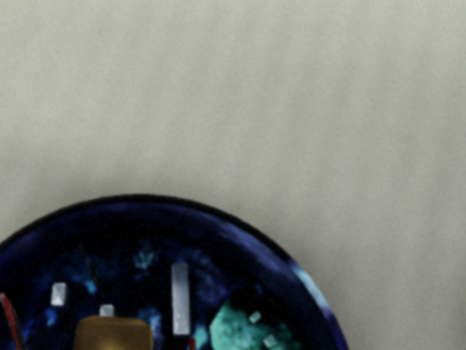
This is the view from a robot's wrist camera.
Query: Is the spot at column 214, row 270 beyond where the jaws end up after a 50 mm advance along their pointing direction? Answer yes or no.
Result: no
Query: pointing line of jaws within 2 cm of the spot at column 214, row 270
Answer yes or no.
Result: yes
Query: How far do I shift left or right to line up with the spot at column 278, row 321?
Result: 15 mm to the right
